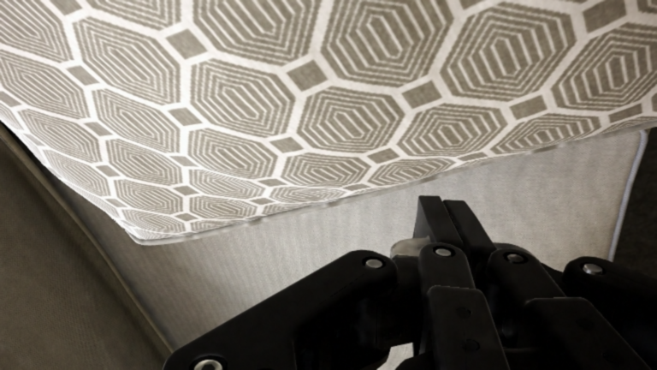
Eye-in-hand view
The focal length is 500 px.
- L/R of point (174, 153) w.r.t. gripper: Left.
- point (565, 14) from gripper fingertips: 82 mm.
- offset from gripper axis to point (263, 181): Left: 73 mm, then down: 21 mm.
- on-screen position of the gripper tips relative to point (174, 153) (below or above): Below.
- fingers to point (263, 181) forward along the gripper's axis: 93 mm.
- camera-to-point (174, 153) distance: 253 mm.
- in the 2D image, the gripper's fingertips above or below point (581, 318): Above.
